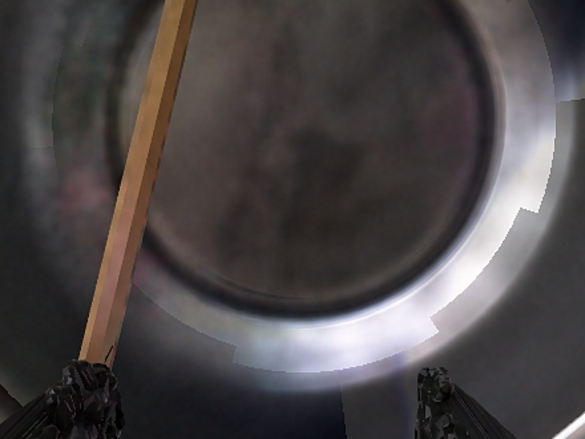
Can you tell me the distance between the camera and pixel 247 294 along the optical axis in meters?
0.225

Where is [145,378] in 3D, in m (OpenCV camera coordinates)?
(-0.042, 0.046, 0.204)

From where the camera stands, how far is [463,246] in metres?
0.219

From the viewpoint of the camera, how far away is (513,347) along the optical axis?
196 millimetres

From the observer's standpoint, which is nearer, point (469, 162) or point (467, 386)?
point (467, 386)

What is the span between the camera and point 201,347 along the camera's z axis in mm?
217

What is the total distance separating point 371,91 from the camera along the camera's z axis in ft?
0.711

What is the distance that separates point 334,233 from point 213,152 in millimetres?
46

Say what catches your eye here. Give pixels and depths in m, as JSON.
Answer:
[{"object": "chopstick", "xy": [124, 265], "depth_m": 0.156}]

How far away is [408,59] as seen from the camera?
8.48 inches

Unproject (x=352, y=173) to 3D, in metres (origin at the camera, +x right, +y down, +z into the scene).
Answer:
(0.019, -0.014, 0.219)

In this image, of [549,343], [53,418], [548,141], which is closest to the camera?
[53,418]

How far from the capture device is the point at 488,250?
0.214 metres

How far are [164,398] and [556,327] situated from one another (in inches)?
4.27

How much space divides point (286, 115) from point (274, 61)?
1.7cm

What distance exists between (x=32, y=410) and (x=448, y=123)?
6.53 inches

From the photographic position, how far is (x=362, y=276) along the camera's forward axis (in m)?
0.222

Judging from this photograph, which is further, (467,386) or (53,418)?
(467,386)
